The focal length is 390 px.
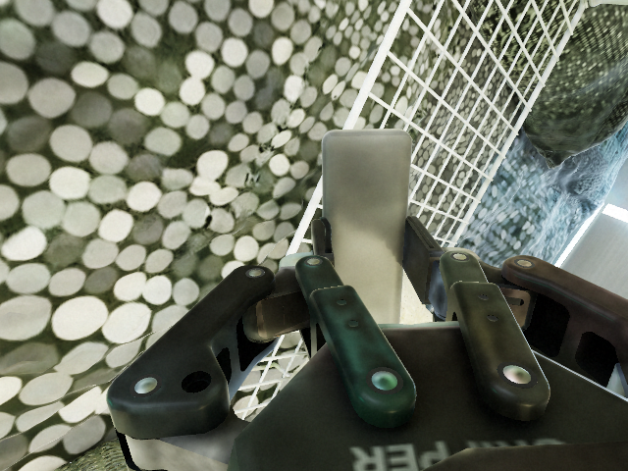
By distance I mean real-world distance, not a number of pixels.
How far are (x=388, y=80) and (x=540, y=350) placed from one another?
412mm

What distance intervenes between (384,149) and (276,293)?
0.072 m

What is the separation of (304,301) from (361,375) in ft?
0.168

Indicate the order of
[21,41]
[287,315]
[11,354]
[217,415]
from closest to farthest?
[217,415]
[287,315]
[21,41]
[11,354]

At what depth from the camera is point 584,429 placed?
2.81 inches

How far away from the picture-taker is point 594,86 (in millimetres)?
551

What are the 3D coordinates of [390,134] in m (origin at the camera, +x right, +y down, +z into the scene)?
(0.029, -0.039, 0.152)

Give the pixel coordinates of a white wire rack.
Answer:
(383, 50)

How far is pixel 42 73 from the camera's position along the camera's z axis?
28.1 centimetres

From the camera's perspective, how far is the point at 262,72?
360mm

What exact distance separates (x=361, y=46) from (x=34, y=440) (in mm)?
542

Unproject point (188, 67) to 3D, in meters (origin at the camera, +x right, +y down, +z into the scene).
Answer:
(-0.101, -0.136, 0.320)

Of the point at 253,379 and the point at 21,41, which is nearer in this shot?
the point at 21,41

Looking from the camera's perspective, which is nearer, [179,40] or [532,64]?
[179,40]

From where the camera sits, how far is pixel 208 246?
439 mm

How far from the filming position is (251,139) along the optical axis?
387 millimetres

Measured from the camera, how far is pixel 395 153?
153 millimetres

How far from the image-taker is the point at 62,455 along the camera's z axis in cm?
43.9
